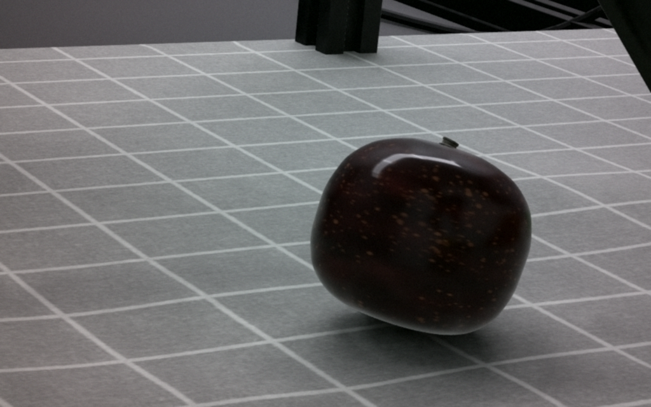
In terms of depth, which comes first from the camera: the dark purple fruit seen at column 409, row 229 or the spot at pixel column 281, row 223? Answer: Weighing the dark purple fruit seen at column 409, row 229 against the spot at pixel column 281, row 223 for camera distance, the nearer is the dark purple fruit seen at column 409, row 229.
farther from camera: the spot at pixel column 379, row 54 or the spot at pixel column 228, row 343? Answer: When the spot at pixel column 379, row 54 and the spot at pixel column 228, row 343 are compared by camera distance, the farther is the spot at pixel column 379, row 54.
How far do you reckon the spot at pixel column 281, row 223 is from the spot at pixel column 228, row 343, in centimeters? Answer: The straight-line distance between the spot at pixel column 281, row 223 and the spot at pixel column 228, row 343 is 12.0 cm.
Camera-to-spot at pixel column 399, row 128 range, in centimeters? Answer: Relative to the camera, the spot at pixel column 399, row 128 sits at a depth of 80.7 cm.
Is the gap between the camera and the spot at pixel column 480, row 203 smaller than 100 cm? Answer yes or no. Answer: yes
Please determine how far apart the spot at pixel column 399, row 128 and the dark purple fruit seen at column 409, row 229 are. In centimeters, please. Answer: Going straight from the spot at pixel column 399, row 128 to the dark purple fruit seen at column 409, row 229 covers 27.8 cm.
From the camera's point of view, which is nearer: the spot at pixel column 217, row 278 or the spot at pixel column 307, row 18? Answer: From the camera's viewpoint, the closer of the spot at pixel column 217, row 278 and the spot at pixel column 307, row 18 is the spot at pixel column 217, row 278.
